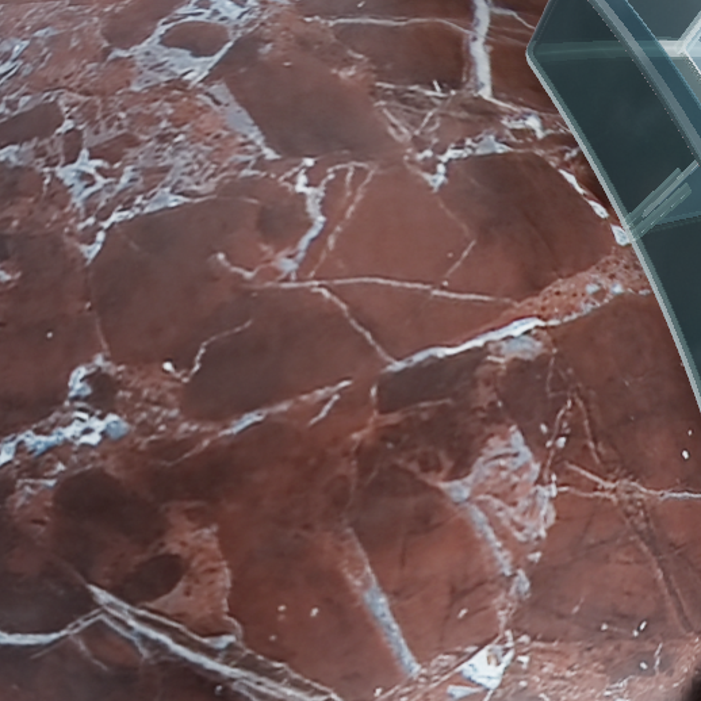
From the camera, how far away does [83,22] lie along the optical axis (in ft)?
0.550

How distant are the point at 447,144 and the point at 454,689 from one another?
139 mm

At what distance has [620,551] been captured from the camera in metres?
0.142

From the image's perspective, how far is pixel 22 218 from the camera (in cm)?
14.6

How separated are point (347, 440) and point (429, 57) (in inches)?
4.64

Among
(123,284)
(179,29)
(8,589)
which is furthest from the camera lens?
(179,29)

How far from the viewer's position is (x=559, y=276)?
0.526ft

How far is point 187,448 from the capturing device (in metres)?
0.135

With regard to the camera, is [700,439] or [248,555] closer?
[248,555]

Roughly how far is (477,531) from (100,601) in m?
0.087

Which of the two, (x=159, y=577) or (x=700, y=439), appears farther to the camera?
(x=700, y=439)

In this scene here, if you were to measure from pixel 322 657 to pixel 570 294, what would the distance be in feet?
0.357

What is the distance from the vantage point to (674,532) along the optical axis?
0.477 ft

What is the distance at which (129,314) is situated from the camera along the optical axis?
0.466 feet

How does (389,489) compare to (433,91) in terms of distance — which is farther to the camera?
(433,91)

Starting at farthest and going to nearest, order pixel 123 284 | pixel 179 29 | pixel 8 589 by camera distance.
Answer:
pixel 179 29 > pixel 123 284 > pixel 8 589

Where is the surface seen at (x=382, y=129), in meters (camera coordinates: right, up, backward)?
(0.010, 0.061, -0.166)

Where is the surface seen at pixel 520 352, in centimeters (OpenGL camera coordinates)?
(4.2, 0.0, -15.2)

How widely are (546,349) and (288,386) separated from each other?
0.212 feet

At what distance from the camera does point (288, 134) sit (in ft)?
0.531

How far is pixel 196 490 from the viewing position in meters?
0.132

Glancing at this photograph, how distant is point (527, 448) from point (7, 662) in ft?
0.435

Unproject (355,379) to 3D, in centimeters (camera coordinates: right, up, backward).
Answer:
(0.1, -0.7, -14.4)
